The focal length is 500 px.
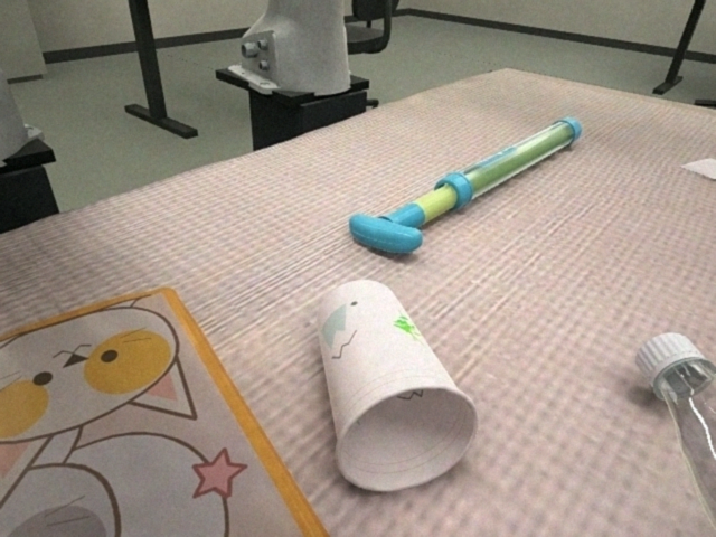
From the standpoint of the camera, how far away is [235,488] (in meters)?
0.160

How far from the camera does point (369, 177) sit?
1.770ft

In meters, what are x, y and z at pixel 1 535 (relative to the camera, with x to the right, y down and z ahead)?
(-0.104, 0.078, 0.144)

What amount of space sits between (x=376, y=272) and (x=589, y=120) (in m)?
0.535

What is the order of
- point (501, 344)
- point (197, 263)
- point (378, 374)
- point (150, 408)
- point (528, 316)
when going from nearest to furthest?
point (150, 408), point (378, 374), point (501, 344), point (528, 316), point (197, 263)

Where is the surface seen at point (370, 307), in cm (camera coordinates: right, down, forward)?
(0.7, 2.1, 26.6)

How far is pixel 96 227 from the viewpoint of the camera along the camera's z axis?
0.428 meters

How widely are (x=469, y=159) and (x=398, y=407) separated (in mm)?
396

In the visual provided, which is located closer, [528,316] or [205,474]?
[205,474]

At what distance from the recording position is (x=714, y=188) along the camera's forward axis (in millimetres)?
555

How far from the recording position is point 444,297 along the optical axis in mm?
368

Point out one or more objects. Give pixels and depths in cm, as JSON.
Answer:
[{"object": "white paper tag", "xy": [705, 169], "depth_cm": 59.4}, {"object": "white paper cup", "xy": [395, 389], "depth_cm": 20.6}, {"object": "toy water gun", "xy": [510, 160], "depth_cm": 52.4}]

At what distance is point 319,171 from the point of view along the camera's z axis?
1.791ft

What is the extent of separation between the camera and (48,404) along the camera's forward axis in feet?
0.600

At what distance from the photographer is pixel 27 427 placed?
174mm

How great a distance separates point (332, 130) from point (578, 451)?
1.667ft

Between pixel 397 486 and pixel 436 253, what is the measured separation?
0.219m

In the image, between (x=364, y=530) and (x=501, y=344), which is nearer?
(x=364, y=530)
